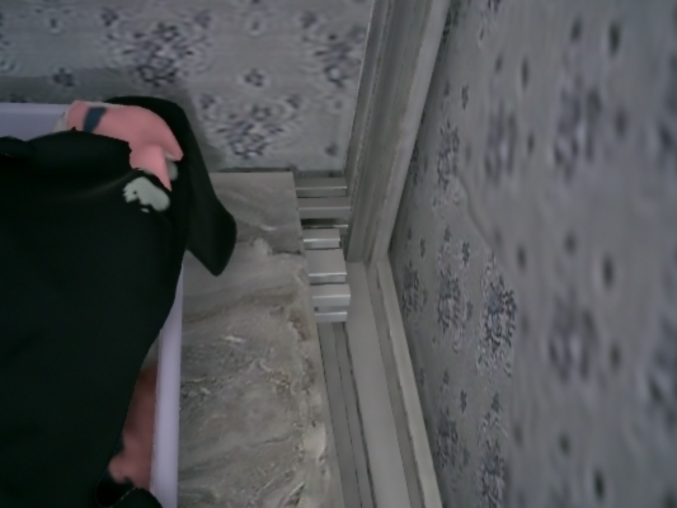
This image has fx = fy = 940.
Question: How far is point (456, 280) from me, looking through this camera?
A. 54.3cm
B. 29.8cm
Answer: A

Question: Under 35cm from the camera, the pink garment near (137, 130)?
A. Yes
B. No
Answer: B

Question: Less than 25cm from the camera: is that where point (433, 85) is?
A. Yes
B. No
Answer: B

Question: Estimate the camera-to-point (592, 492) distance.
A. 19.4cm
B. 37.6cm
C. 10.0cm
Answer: B

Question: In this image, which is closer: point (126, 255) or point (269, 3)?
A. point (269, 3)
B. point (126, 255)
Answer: B

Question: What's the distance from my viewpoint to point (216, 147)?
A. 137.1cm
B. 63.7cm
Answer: B

